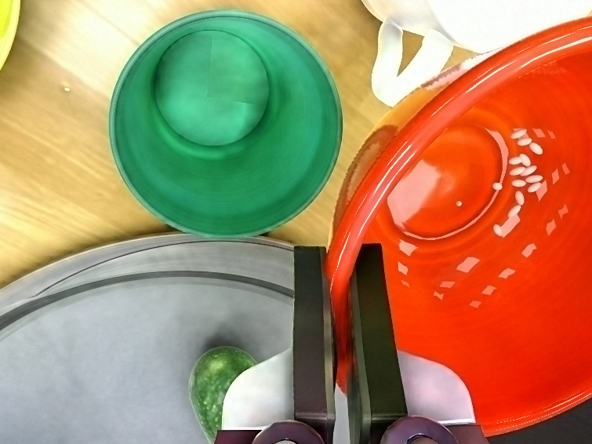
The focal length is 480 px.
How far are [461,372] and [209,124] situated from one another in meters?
0.157

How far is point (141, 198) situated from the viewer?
0.516 ft

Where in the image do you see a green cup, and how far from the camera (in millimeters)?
(234, 164), 219 millimeters

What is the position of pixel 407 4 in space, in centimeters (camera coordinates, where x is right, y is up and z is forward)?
(4.0, 7.8, 17.3)

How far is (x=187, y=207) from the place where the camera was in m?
0.178

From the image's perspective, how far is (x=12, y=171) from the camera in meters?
0.224

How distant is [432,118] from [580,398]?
4.08 inches

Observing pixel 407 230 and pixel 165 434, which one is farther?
pixel 165 434

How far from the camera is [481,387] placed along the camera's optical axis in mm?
142

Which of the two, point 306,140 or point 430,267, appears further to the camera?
point 306,140

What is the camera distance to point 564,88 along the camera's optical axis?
0.421ft

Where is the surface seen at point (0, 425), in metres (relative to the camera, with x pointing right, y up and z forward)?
(-0.171, -0.118, 0.280)

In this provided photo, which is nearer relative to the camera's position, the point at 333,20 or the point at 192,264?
the point at 333,20

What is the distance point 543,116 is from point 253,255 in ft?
0.532

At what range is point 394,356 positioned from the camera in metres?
0.081

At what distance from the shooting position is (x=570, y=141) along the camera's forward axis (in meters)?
0.142

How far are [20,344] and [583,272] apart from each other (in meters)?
0.268

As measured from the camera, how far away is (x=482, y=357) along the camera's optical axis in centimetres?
14.9
